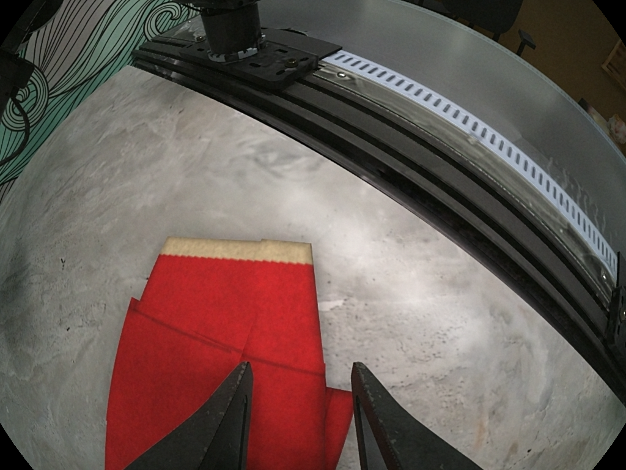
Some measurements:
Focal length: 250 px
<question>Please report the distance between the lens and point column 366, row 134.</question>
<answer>The depth is 19.0cm.</answer>
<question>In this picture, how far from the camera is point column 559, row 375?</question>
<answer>About 10.6cm.</answer>
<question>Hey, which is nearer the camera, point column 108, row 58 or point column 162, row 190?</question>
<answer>Point column 162, row 190 is nearer the lens.</answer>
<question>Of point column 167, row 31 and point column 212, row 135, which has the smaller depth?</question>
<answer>Point column 212, row 135, it seems.</answer>
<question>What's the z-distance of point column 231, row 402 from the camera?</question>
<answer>Roughly 6.4cm.</answer>
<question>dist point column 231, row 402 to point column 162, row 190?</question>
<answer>They're about 16.5cm apart.</answer>
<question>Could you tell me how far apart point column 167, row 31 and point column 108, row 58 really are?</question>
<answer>Roughly 12.9cm in a straight line.</answer>
